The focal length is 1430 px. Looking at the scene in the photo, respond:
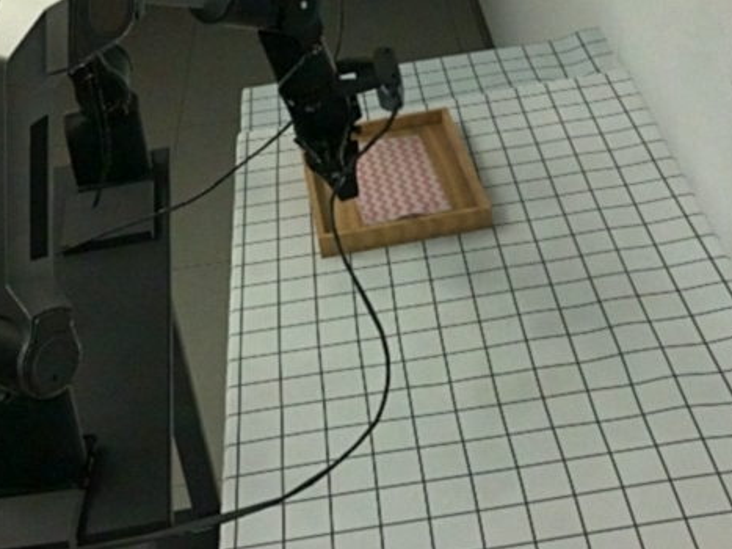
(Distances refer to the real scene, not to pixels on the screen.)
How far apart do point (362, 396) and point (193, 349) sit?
1.60 meters

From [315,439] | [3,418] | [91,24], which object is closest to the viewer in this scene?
[91,24]

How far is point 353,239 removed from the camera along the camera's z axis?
5.067ft

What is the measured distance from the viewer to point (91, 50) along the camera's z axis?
43.69 inches

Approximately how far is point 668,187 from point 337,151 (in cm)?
40.7

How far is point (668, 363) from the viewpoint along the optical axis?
1.29 meters

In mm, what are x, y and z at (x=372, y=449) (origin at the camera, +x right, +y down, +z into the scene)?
(5, 152, 1239)

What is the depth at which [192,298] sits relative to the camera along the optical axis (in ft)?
10.04

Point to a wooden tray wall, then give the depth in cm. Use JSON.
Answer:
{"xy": [478, 215], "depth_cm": 154.9}

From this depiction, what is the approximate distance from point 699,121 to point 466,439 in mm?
479

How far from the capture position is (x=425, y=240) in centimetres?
155.4

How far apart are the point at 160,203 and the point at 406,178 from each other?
0.961 feet

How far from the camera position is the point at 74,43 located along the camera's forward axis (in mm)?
1095

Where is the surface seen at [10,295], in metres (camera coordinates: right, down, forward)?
(-0.283, 0.017, 1.138)

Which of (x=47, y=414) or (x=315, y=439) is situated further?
(x=315, y=439)

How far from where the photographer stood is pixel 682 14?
1.51 metres

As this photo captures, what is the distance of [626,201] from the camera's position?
1570 mm
